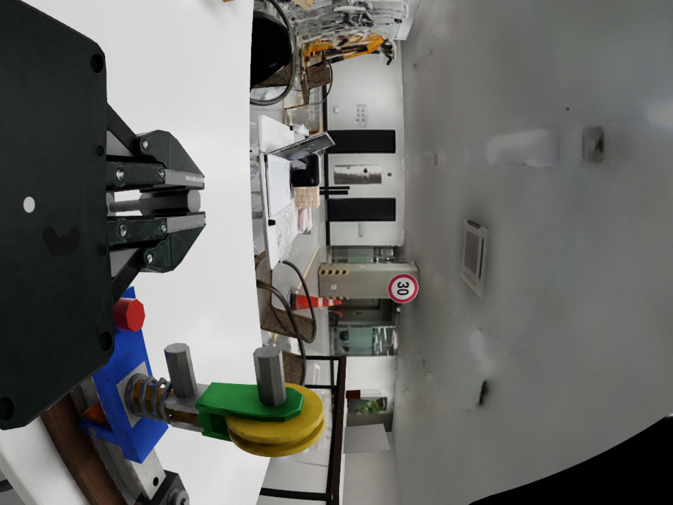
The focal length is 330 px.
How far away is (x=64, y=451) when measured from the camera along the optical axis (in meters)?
0.140

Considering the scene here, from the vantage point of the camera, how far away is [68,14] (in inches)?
5.51

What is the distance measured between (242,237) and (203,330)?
0.739ft

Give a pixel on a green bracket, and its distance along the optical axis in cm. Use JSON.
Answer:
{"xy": [212, 397], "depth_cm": 16.2}

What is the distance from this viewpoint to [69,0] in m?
0.135

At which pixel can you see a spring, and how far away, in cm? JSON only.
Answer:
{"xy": [147, 412], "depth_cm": 15.7}

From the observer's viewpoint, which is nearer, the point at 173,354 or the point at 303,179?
the point at 173,354

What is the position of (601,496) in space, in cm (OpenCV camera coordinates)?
(1.9, 1.7, 1.3)

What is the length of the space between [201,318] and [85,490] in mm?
289

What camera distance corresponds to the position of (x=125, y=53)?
0.225m

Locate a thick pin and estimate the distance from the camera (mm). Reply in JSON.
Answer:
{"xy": [268, 378], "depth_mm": 154}

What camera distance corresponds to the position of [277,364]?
0.156 metres

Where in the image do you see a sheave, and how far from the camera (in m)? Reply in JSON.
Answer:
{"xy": [305, 433], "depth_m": 0.145}

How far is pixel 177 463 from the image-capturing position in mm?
306

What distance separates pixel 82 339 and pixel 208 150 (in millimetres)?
443

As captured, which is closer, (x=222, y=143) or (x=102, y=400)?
(x=102, y=400)

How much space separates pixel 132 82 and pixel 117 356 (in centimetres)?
25.6

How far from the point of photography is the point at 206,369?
1.397ft

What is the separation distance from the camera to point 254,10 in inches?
43.44

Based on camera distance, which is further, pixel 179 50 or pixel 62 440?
pixel 179 50

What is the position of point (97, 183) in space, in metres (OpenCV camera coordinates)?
(-0.057, -0.017, 0.062)
